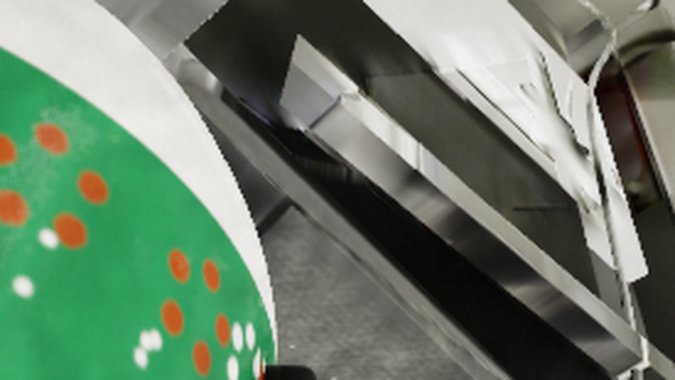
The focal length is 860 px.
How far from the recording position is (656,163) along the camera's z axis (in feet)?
3.854

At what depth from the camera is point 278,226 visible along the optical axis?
1.562 feet

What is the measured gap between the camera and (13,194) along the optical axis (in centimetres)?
7.3

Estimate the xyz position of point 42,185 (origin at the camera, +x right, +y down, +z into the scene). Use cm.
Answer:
(-2.6, 0.0, 7.6)

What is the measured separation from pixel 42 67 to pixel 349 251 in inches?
16.33

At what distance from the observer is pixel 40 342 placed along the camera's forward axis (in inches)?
2.68

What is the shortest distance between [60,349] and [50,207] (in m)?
0.013

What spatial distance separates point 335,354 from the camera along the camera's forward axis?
0.554 m

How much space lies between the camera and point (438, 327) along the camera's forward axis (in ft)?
1.807

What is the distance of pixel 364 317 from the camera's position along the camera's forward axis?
0.527 m

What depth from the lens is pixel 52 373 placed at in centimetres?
6.8

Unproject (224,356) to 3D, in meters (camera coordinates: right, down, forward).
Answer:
(-0.012, 0.018, 0.091)

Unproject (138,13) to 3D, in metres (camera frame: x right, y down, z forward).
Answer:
(-0.091, -0.081, 0.385)

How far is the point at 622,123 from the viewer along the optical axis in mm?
1234
